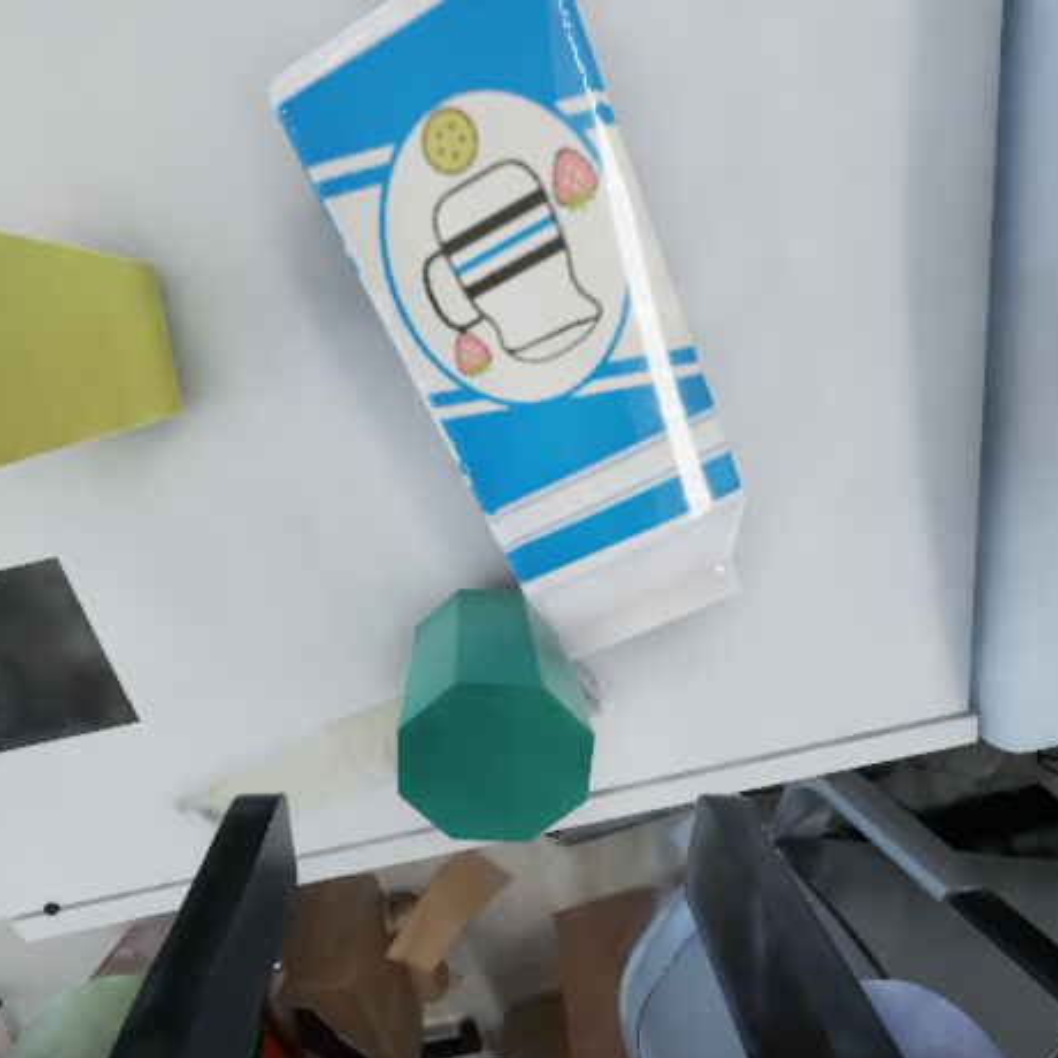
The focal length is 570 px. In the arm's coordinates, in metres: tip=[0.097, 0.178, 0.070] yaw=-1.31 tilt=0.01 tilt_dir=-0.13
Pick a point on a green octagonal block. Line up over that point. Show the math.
Green octagonal block: pixel (502, 691)
Spot straight below the gripper: (486, 758)
Offset right in the image: about 0.003 m
Offset up in the image: about 0.015 m
Image right, in the arm's axes = (cos(yaw), sin(yaw)) = (cos(-1.31), sin(-1.31)) = (0.258, -0.966)
Image up, in the arm's axes = (-sin(yaw), cos(yaw)) = (0.966, 0.258)
Move = offset right * image right + offset up * image up = 0.003 * (0.258, -0.966) + 0.015 * (0.966, 0.258) = (0.015, 0.001) m
Goal = tip + move = (0.097, 0.178) + (0.015, 0.001) = (0.112, 0.179) m
Length of the move = sqrt(0.015^2 + 0.001^2) = 0.015 m
Lined up before the move (within 0.02 m)? 0.015 < 0.02, so yes
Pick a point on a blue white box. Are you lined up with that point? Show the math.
Blue white box: pixel (537, 288)
Spot straight below the gripper: (486, 758)
Offset right in the image: about 0.006 m
Offset up in the image: about 0.080 m
Image right, in the arm's axes = (cos(yaw), sin(yaw)) = (cos(-1.31), sin(-1.31)) = (0.258, -0.966)
Image up, in the arm's axes = (-sin(yaw), cos(yaw)) = (0.966, 0.258)
Move = offset right * image right + offset up * image up = 0.006 * (0.258, -0.966) + 0.080 * (0.966, 0.258) = (0.079, 0.015) m
Goal = tip + move = (0.097, 0.178) + (0.079, 0.015) = (0.176, 0.193) m
Length of the move = sqrt(0.079^2 + 0.015^2) = 0.080 m
Lined up (within 0.02 m)? 0.080 >= 0.02, so no
